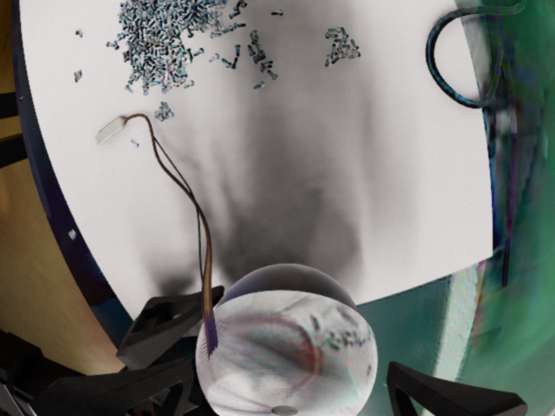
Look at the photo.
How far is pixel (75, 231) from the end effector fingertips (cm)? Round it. 23 centimeters in a straight line.
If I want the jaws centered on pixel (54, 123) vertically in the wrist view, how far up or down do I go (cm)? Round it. Estimate: 14 centimeters up.
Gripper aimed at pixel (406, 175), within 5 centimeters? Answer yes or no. no
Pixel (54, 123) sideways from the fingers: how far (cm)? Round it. Around 20 centimeters to the left.
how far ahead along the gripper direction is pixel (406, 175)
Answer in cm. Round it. About 7 centimeters along the axis.
